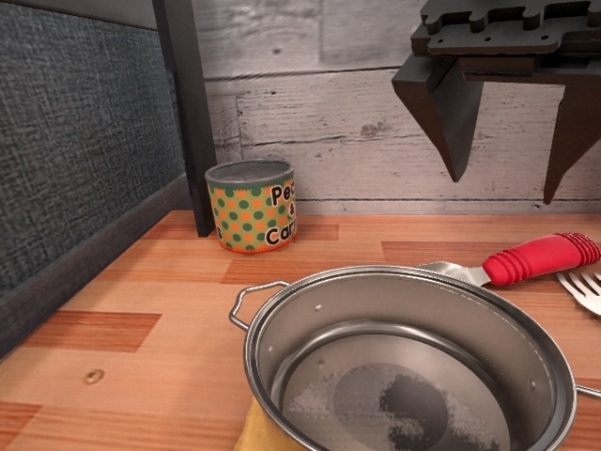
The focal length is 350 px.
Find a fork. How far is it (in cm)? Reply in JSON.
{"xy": [589, 304], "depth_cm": 18.8}
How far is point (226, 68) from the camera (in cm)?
28.9
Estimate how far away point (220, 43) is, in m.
0.28
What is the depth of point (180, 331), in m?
0.19
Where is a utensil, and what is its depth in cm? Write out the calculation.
Location: (507, 271)
Edge pixels: (504, 249), (512, 283)
Apparent size = sqrt((512 - 504)^2 + (283 - 249)^2) = 35 px
Actual size: about 2.2 cm
Depth = focal length * actual size / apparent size = 350 * 2.2 / 35 = 22.0 cm
